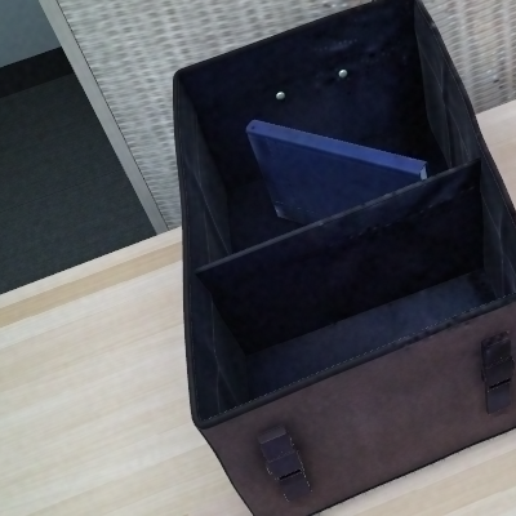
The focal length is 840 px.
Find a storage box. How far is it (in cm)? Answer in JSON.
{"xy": [370, 288], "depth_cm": 86.7}
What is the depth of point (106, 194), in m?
2.37
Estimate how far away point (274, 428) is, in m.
0.66
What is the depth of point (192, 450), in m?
0.84
